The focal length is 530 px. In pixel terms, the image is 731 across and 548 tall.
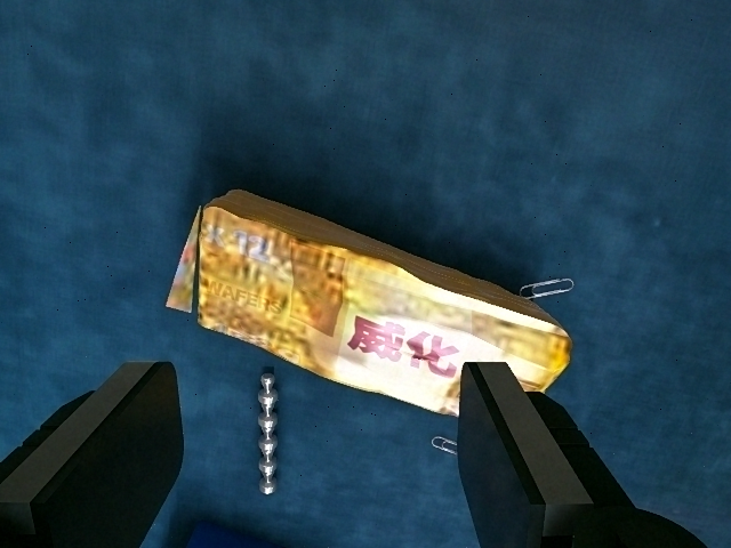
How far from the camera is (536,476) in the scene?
5.9 centimetres

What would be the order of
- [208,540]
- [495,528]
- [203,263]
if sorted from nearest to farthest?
1. [495,528]
2. [203,263]
3. [208,540]

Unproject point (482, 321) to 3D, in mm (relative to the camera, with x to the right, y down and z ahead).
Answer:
(52, 21, 235)

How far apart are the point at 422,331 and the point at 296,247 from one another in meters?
0.07

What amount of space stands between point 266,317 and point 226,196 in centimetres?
5.8

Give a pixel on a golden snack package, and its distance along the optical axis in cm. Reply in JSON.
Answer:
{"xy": [409, 343], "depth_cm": 23.7}

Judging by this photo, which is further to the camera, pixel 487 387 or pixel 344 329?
pixel 344 329

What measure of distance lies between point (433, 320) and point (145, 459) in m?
0.17

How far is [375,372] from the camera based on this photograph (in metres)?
0.24

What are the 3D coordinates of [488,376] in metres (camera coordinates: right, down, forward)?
(0.019, 0.016, 0.082)

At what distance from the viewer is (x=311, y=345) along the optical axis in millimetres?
241

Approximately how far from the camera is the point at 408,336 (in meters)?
0.24

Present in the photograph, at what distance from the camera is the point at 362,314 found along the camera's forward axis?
0.23m

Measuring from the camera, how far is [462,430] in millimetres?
91

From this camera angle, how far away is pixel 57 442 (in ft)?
0.21

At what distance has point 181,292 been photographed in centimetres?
23.7

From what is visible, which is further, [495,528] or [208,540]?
[208,540]

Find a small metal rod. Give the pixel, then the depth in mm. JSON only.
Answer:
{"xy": [268, 421], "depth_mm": 302}

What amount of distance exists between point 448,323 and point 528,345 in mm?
37
